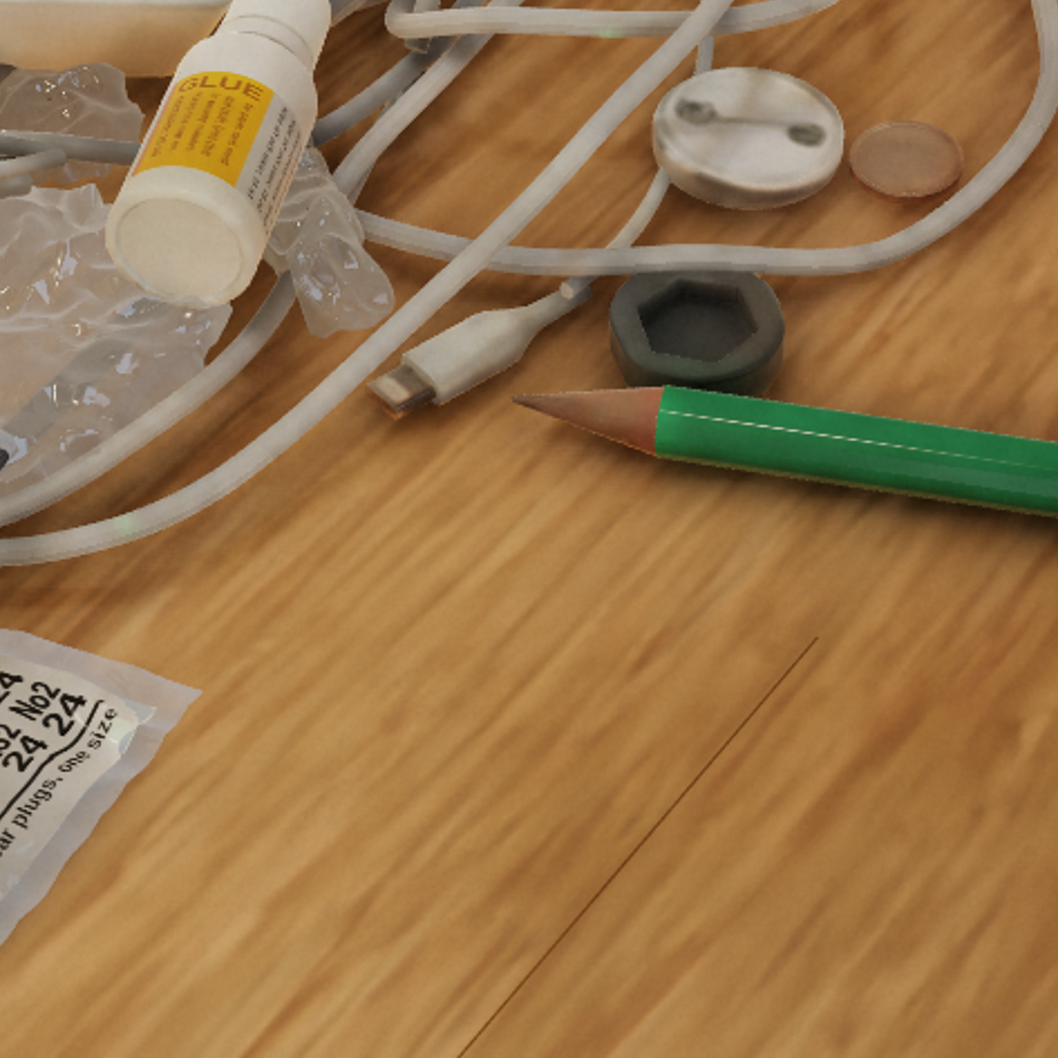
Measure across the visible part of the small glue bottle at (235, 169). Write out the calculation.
Physical span ~ 2.3 cm
Edge pixels: (149, 129), (286, 193)
Apparent span = sqrt((286 - 149)**2 + (193 - 129)**2) = 151 px
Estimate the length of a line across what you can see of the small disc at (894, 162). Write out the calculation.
Physical span ~ 1.9 cm
Edge pixels: (849, 162), (964, 162)
Apparent span = 964 - 849 = 115 px
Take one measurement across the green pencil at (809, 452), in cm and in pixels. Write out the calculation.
Physical span ~ 1.1 cm
Edge pixels: (805, 480), (816, 407)
Apparent span = sqrt((816 - 805)**2 + (480 - 407)**2) = 74 px
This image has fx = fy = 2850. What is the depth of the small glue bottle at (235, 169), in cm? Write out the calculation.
Distance = focal length * physical span / apparent span = 2850 * 2.3 / 151 = 43.4 cm
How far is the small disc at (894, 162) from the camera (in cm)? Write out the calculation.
Distance = focal length * physical span / apparent span = 2850 * 1.9 / 115 = 47.1 cm
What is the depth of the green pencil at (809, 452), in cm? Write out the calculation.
Distance = focal length * physical span / apparent span = 2850 * 1.1 / 74 = 42.4 cm
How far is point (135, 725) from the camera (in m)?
0.389
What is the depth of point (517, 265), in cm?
44.4
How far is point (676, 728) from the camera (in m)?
0.390
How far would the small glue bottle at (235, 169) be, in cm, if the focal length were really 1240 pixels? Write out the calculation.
Distance = focal length * physical span / apparent span = 1240 * 2.3 / 151 = 18.9 cm
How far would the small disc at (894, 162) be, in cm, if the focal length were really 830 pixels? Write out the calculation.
Distance = focal length * physical span / apparent span = 830 * 1.9 / 115 = 13.7 cm
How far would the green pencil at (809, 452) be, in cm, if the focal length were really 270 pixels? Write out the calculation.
Distance = focal length * physical span / apparent span = 270 * 1.1 / 74 = 4.0 cm
